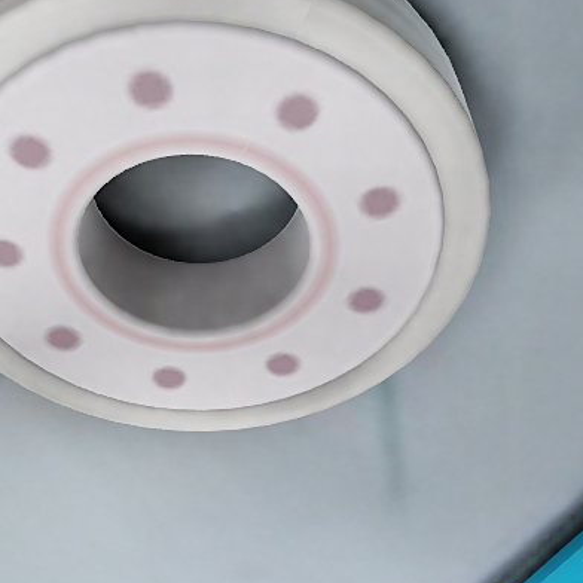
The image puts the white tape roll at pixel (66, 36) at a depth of 6.9cm.
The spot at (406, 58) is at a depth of 7.2cm.
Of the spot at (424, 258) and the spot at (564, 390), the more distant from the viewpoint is the spot at (564, 390).
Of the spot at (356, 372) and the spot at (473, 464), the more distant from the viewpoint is the spot at (473, 464).
